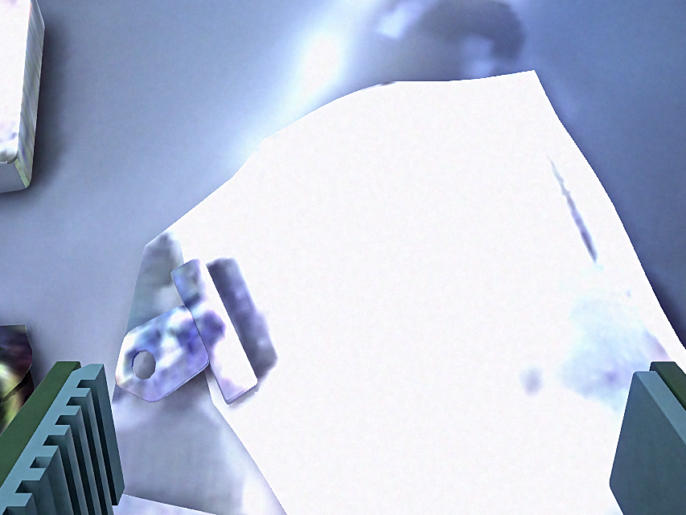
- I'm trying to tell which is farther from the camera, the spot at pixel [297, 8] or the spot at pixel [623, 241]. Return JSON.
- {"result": "spot at pixel [297, 8]"}
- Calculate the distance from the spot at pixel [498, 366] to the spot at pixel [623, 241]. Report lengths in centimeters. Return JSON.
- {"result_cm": 8.7}
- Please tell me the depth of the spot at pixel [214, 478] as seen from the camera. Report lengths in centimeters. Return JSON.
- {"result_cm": 28.4}
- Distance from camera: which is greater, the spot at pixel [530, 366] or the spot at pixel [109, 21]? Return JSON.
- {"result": "spot at pixel [109, 21]"}
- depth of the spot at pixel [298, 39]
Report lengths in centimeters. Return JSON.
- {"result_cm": 37.1}
